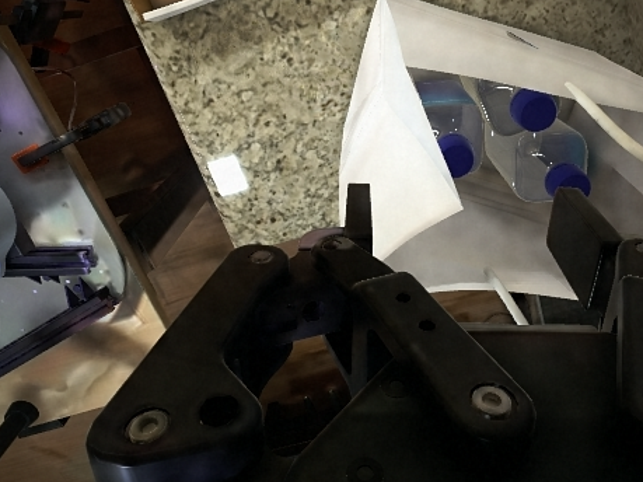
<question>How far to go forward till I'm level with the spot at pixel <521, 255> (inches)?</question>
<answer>Around 5 inches</answer>
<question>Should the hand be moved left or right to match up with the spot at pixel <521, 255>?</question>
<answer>Right</answer>
